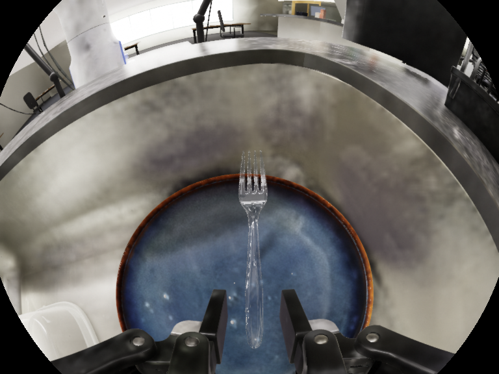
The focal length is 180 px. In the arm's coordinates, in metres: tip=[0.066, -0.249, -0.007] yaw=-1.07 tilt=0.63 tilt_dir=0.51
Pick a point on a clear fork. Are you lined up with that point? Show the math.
Clear fork: at (253, 198)
Spot straight below the gripper: (252, 304)
Gap right in the image ≈ 0.001 m
Gap up in the image ≈ 0.093 m
Image right, in the arm's axes = (cos(yaw), sin(yaw)) = (cos(-1.07), sin(-1.07)) = (0.480, -0.877)
Image up, in the arm's axes = (-sin(yaw), cos(yaw)) = (0.877, 0.480)
Move = gap right × image right + gap up × image up = 0.001 × (0.480, -0.877) + 0.093 × (0.877, 0.480) = (0.082, 0.044) m
Goal = tip + move = (0.066, -0.249) + (0.082, 0.044) = (0.148, -0.205) m
Distance to move = √(0.082² + 0.044²) = 0.093 m
Lined up (within 0.02 m)? 0.093 ≥ 0.02, so no
